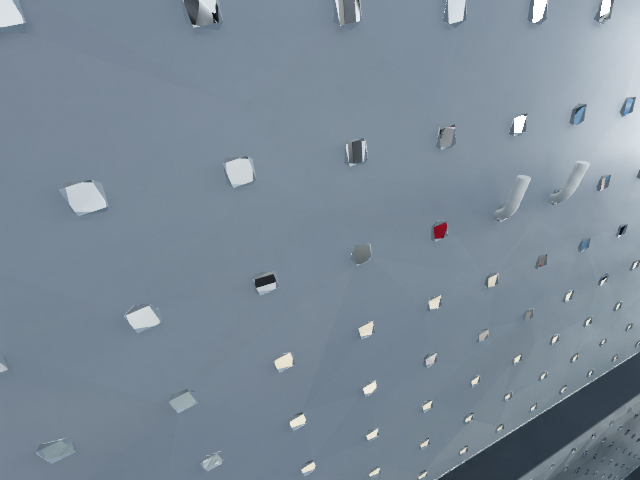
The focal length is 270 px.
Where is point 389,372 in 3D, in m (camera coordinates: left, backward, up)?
(-0.023, -0.090, -0.045)

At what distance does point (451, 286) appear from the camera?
0.282 ft

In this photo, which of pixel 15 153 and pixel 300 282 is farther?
pixel 300 282

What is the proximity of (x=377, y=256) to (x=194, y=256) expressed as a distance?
4.4cm

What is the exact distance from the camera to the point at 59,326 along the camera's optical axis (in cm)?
4.9

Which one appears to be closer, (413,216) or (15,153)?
(15,153)

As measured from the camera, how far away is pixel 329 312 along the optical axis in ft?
0.23

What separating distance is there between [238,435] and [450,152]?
9.5 centimetres

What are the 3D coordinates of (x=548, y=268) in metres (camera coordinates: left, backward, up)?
(-0.089, -0.104, -0.011)

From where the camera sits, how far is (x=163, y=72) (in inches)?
1.66

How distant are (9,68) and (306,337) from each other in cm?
7.2

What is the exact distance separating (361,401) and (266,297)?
0.183 feet

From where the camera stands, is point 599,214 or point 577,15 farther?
point 599,214

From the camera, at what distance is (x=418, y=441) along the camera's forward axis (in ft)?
0.37

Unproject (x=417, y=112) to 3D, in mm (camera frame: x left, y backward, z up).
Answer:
(-22, -61, 29)

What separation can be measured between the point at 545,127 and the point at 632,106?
4.1 centimetres

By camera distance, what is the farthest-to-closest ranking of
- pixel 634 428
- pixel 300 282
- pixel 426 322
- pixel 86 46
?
pixel 634 428, pixel 426 322, pixel 300 282, pixel 86 46

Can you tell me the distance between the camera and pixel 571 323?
12.9 centimetres

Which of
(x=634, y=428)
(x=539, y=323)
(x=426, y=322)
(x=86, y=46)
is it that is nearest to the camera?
(x=86, y=46)

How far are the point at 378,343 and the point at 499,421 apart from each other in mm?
111

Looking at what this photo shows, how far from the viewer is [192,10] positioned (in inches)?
14.77

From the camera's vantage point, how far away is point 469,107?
2.56 inches

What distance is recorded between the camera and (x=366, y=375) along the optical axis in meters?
0.09
